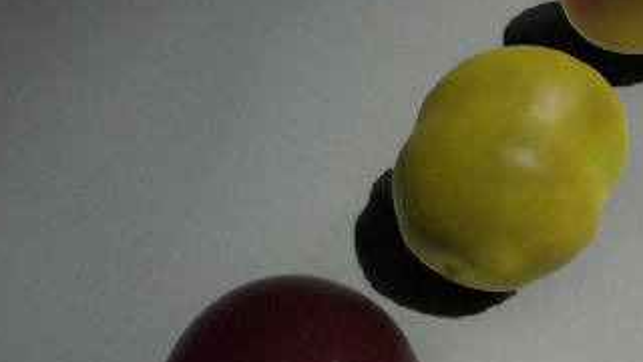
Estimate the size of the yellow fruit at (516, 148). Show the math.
Physical size ≈ 5.3 cm
Endpoints: (457, 283), (559, 50)
Size in the image = √((559 - 457)² + (283 - 50)²) = 254 px
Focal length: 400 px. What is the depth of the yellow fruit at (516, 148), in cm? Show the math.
Distance from the camera = focal length · physical size / size in the image = 400 · 5.3 / 254 = 8.3 cm
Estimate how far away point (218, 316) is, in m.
0.067
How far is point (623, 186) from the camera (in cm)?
12.3
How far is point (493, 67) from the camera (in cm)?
8.6
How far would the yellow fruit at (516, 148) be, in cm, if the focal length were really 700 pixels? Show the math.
Distance from the camera = focal length · physical size / size in the image = 700 · 5.3 / 254 = 14.6 cm
